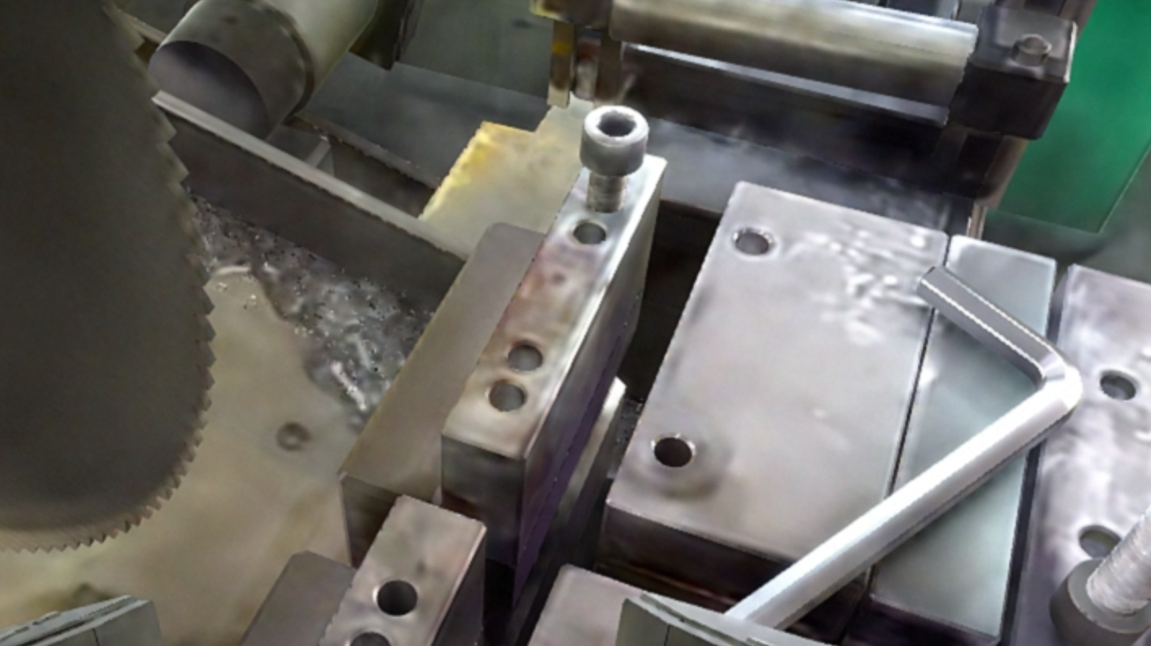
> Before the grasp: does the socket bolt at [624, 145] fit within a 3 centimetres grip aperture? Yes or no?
Yes.
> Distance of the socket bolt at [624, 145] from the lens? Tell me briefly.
Relative to the camera, the socket bolt at [624, 145] sits at a depth of 27.4 centimetres.
